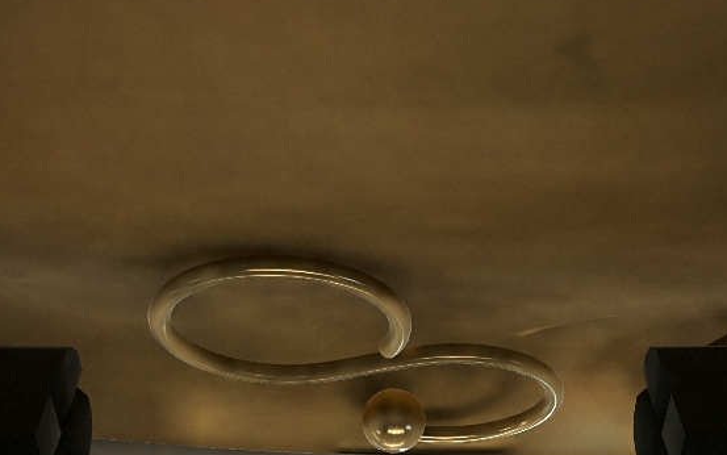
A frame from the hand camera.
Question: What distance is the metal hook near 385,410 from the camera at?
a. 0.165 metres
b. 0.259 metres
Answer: a.

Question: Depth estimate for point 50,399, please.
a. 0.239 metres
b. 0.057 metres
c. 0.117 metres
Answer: c.

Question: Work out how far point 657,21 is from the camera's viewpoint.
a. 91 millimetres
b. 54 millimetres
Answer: a.

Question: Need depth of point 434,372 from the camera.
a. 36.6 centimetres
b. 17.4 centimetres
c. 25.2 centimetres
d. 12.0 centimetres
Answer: b.

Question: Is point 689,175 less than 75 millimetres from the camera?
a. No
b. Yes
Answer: a.

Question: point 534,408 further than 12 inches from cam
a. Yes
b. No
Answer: b.

